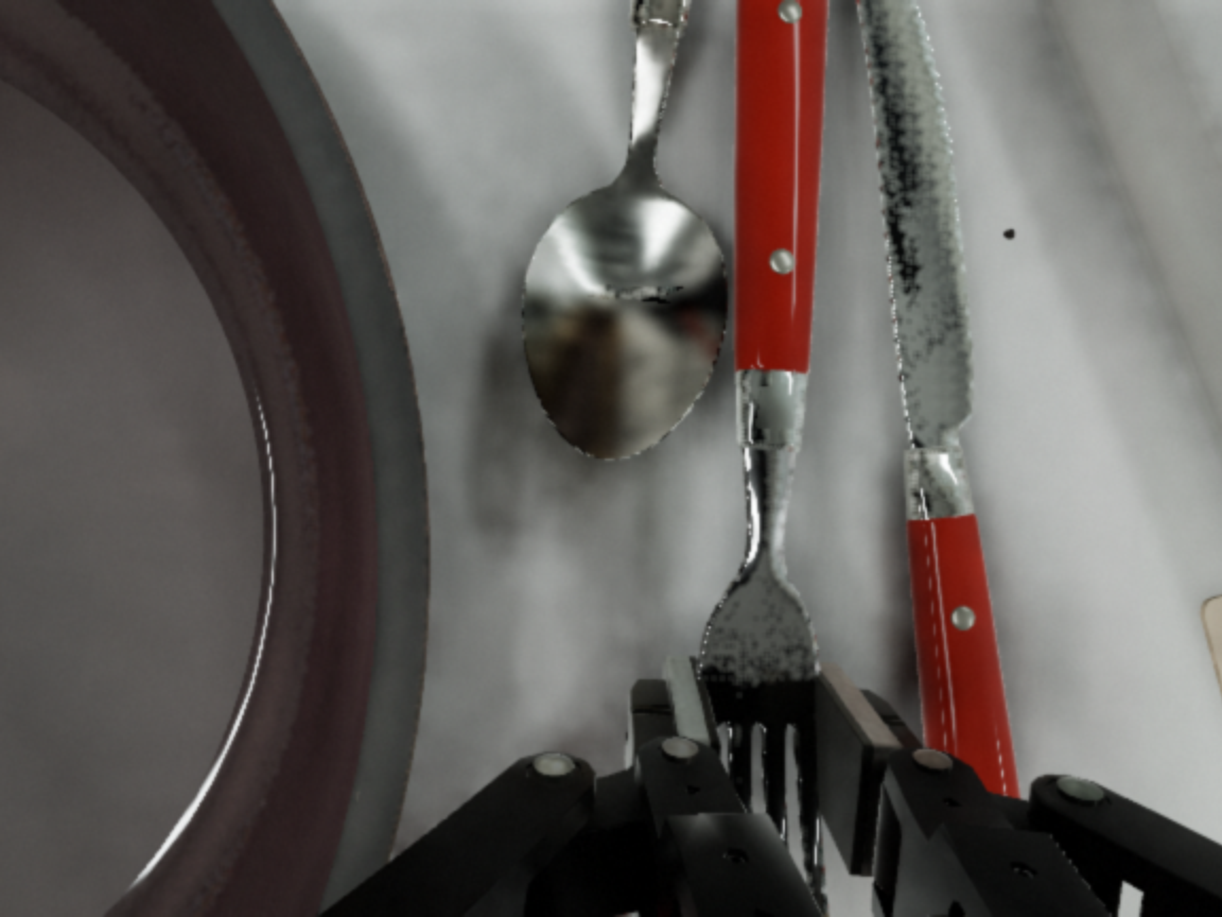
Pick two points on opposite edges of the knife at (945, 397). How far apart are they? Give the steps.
Real size ≈ 1.5 cm
Endpoints: (901, 402), (973, 395)
Size in the image = √((973 - 901)² + (402 - 395)²) = 72 px
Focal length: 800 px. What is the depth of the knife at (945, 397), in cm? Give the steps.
Distance = focal length · real size / size in the image = 800 · 1.5 / 72 = 16.7 cm
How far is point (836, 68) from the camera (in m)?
0.175
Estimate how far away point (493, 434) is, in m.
0.174
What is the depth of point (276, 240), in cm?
16.0
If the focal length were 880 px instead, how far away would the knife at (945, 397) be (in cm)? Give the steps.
Distance = focal length · real size / size in the image = 880 · 1.5 / 72 = 18.3 cm
